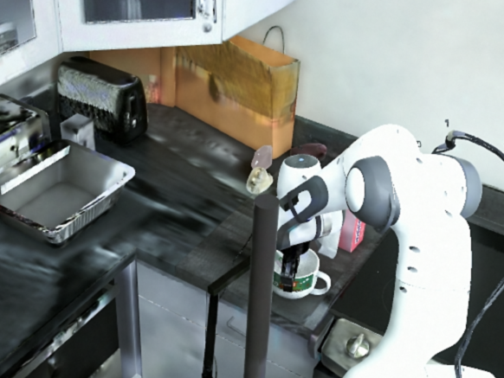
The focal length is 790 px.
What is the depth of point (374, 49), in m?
2.125
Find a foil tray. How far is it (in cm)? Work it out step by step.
Position in the image: (44, 186)
Opposite edges: (8, 226), (102, 154)
Size in pixels = √((102 − 8)² + (226 − 154)²) = 118 px
Physical size ≈ 30.6 cm
Depth = focal length × physical size / size in pixels = 790 × 30.6 / 118 = 204.9 cm
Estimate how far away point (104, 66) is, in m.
2.339
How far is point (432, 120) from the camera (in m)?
2.145
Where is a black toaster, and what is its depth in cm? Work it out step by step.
Position in the image: (112, 123)
Opposite edges: (57, 84), (147, 118)
Size in pixels = √((147 − 57)² + (118 − 84)²) = 96 px
Physical size ≈ 28.1 cm
Depth = focal length × physical size / size in pixels = 790 × 28.1 / 96 = 231.2 cm
